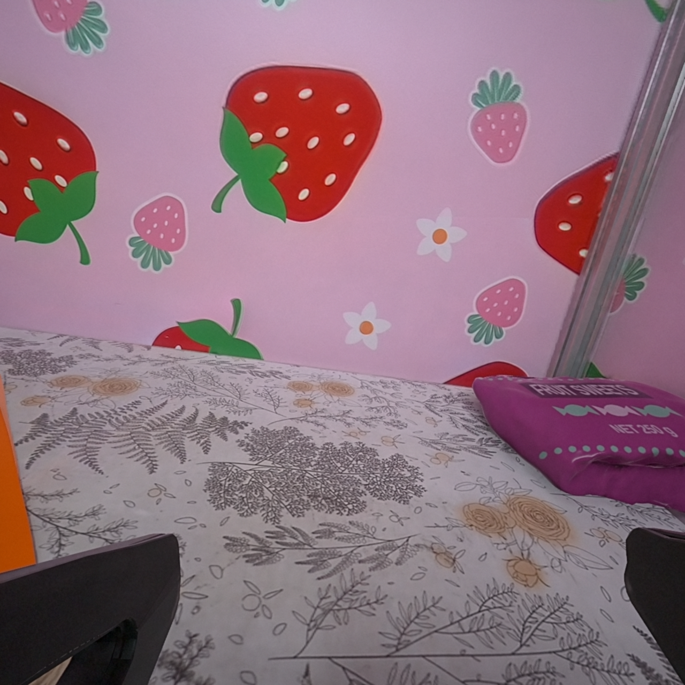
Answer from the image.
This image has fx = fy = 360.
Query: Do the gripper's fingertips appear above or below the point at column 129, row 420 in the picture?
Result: below
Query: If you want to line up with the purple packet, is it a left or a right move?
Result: right
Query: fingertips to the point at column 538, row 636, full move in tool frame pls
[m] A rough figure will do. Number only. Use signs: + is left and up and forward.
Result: -0.08, -0.10, 0.10
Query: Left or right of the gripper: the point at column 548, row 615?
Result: right
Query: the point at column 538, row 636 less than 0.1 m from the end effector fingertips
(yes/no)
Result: no
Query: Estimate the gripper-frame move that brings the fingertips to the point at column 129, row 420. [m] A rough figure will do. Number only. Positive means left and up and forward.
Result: 0.18, -0.03, 0.22
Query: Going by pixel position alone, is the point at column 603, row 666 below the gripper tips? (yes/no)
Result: yes
